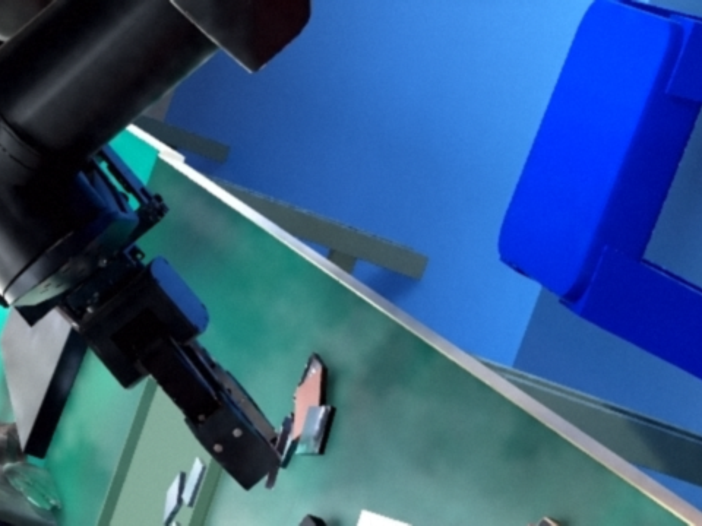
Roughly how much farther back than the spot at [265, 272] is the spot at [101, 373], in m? 0.47
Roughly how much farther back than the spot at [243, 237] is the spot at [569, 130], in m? 0.39
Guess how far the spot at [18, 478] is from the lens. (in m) 2.70
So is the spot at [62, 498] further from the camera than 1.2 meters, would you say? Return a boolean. true
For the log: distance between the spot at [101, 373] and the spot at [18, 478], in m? 0.13
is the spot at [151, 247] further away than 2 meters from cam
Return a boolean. true
